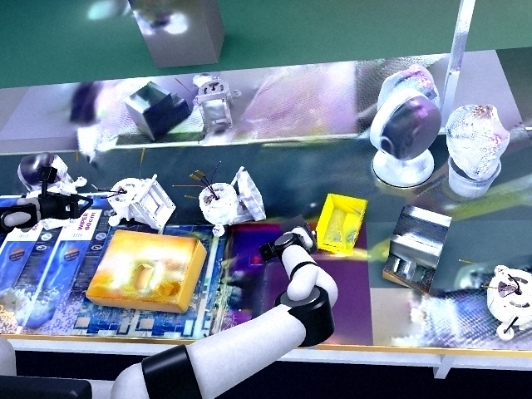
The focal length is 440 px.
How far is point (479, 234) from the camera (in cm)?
127.1
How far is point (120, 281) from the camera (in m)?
1.28
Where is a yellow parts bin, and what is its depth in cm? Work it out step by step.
Location: (352, 208)
Endpoints: (320, 218), (359, 229)
Size in pixels = sqrt((359 - 320)^2 + (229 - 218)^2) = 41 px
Physical size ≈ 11.8 cm
Distance from the camera = focal length * physical size / size in pixels = 440 * 11.8 / 41 = 126.6 cm
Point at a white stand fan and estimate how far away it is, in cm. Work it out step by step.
Location: (411, 161)
Endpoints: (395, 186), (412, 88)
Size in pixels = sqrt((412 - 395)^2 + (186 - 88)^2) = 99 px
Physical size ≈ 30.8 cm
Distance from the camera = focal length * physical size / size in pixels = 440 * 30.8 / 99 = 136.9 cm
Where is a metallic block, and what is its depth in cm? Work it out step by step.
Location: (408, 250)
Endpoints: (403, 284), (427, 210)
Size in pixels = sqrt((427 - 403)^2 + (284 - 210)^2) = 78 px
Physical size ≈ 21.2 cm
Distance from the camera = focal length * physical size / size in pixels = 440 * 21.2 / 78 = 119.6 cm
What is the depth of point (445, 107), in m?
1.48
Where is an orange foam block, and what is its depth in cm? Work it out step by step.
Location: (171, 268)
Endpoints: (98, 266), (198, 277)
Size in pixels = sqrt((198 - 98)^2 + (277 - 266)^2) = 101 px
Physical size ≈ 30.6 cm
Distance from the camera = focal length * physical size / size in pixels = 440 * 30.6 / 101 = 133.3 cm
